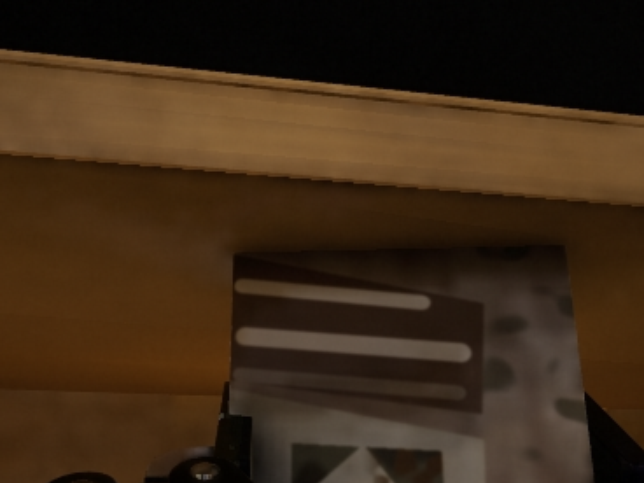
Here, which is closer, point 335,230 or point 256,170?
point 256,170

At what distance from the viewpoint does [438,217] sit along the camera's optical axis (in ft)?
0.438

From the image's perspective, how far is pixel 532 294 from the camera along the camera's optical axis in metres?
0.146

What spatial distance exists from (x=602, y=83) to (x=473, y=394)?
6.2 centimetres

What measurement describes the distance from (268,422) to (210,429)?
0.263 metres

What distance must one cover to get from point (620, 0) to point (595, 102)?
0.024m

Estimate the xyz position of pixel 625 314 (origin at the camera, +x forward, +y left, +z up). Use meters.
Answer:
(0.207, -0.086, -0.021)

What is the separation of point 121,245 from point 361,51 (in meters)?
0.063

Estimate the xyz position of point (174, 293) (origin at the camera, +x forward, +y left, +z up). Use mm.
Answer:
(183, 39, -13)

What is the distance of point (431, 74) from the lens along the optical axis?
0.125 meters

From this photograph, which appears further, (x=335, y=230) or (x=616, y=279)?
(x=616, y=279)

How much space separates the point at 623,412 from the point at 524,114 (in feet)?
1.242

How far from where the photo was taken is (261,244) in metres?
0.146

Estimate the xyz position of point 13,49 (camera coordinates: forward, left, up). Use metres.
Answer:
(0.109, 0.048, 0.030)

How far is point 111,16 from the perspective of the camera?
0.376ft

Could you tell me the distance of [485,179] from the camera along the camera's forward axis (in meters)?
0.123

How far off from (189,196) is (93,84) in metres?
0.024

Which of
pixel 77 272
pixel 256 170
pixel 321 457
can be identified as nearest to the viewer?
pixel 256 170

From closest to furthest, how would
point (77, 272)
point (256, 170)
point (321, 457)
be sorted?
point (256, 170), point (321, 457), point (77, 272)

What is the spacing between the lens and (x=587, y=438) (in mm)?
136

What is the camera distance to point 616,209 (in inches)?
5.14

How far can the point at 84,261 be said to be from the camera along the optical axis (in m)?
0.156
